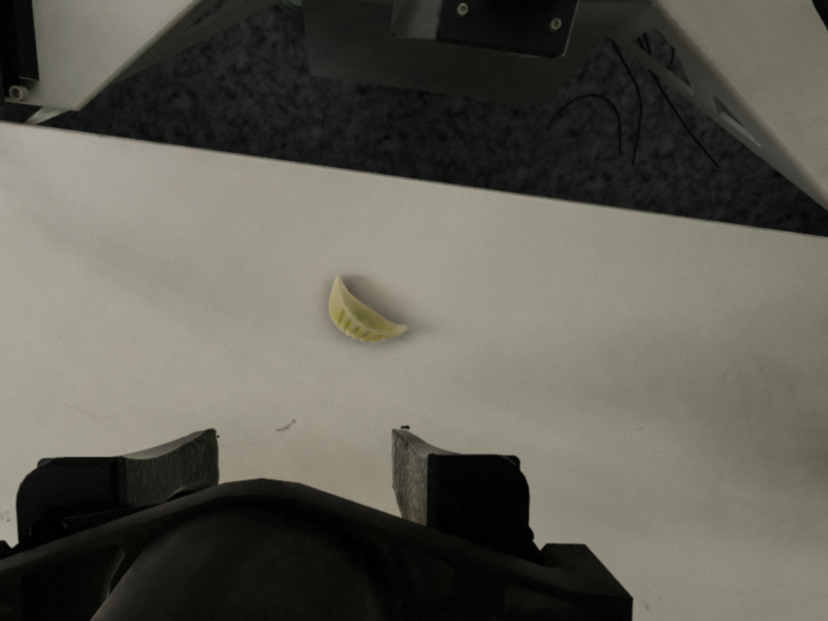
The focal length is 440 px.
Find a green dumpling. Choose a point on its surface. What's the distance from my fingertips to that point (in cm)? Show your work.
Where the fingertips would meet: pixel (305, 458), depth ≈ 17.4 cm
Green dumpling: pixel (343, 302), depth ≈ 25.4 cm
Ahead = object depth - fingertip depth = 25.4 - 17.4 = 8.0 cm
Right of the fingertips ≈ 1.4 cm
Down from the fingertips ≈ -6.4 cm
Straight-line distance = √(ahead² + right² + down²) = √(8.0² + 1.4² + (-6.4)²) = 10.3 cm
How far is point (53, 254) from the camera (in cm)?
27.6
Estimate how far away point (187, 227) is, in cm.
26.7
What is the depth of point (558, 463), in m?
0.318
